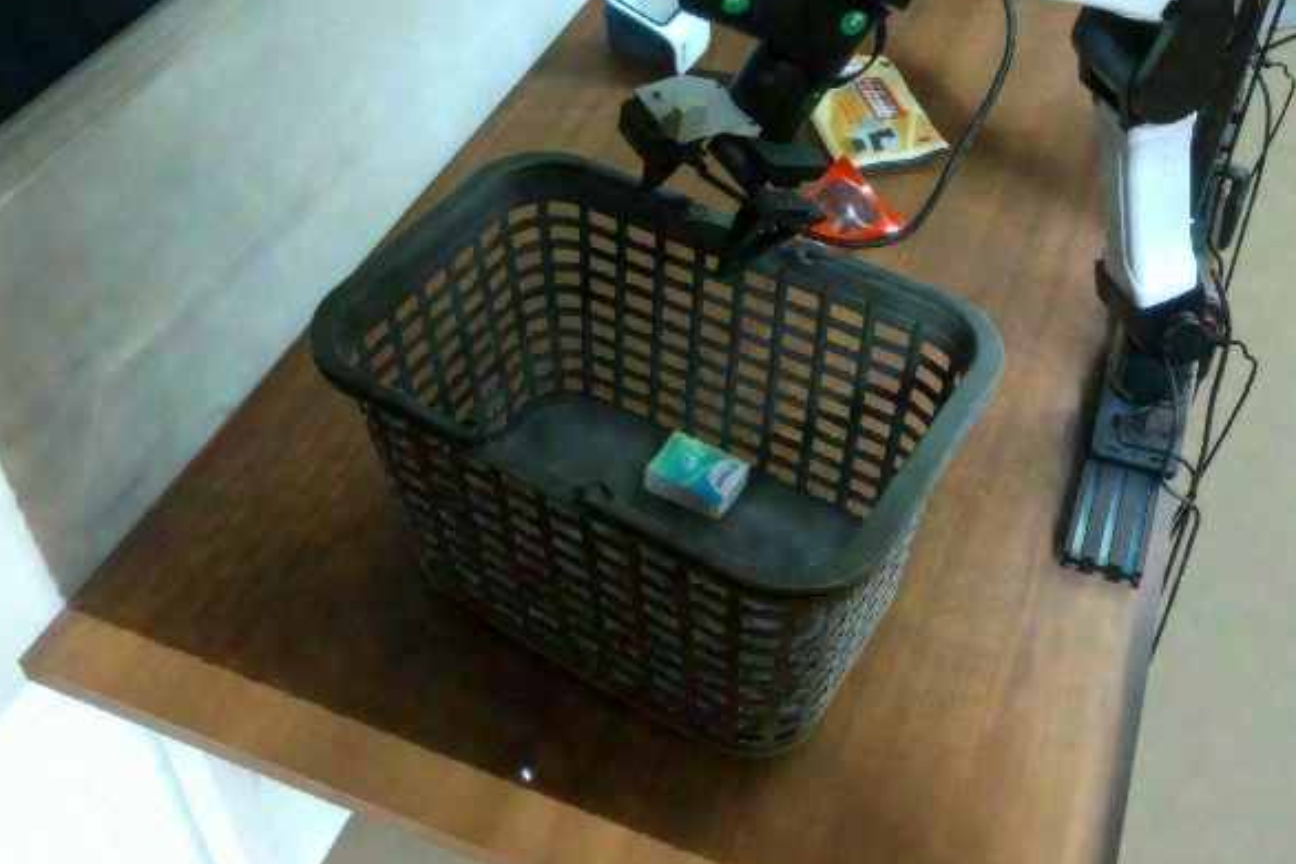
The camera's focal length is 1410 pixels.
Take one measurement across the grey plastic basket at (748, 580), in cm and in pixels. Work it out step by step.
Physical span ≈ 35.8 cm
Edges: (514, 636), (722, 212)
Span in the image = √((722 − 514)² + (636 − 212)²) = 472 px
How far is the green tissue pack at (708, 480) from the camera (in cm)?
114.9
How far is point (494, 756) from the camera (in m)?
1.039
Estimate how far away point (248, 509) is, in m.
1.232
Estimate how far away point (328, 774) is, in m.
1.034
